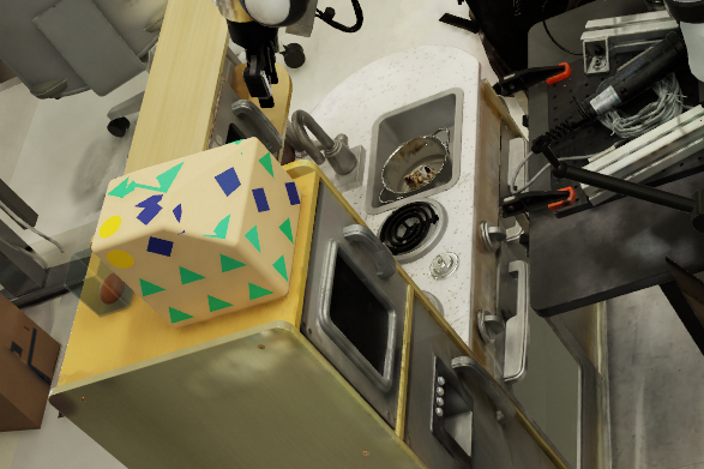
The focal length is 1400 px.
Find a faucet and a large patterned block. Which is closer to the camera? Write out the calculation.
Faucet: pixel (328, 143), depth: about 247.8 cm
Large patterned block: pixel (172, 242), depth: about 166.0 cm
Comparison: 166.0 < 247.8
Closer to the camera: large patterned block
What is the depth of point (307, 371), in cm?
173.0
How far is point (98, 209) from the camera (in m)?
4.066
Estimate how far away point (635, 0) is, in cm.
216.5
